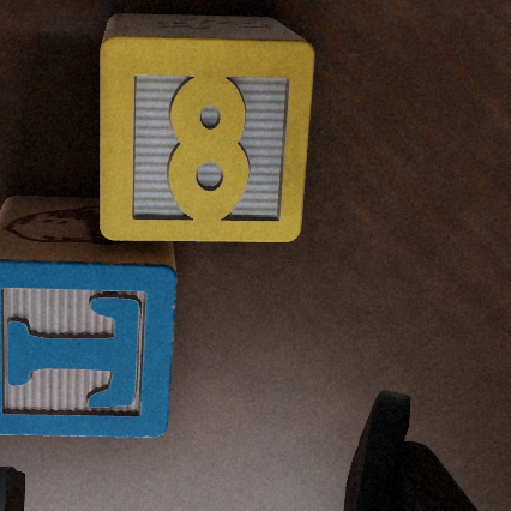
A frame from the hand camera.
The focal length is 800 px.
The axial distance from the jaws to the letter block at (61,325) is 3.0 cm.
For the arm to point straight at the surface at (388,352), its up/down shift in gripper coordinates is 2.6 cm down.
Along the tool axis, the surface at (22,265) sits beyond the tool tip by 2.9 cm.
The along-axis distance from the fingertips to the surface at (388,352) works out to 6.0 cm.
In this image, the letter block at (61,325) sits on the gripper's left.
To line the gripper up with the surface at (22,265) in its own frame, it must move 1.2 cm up.
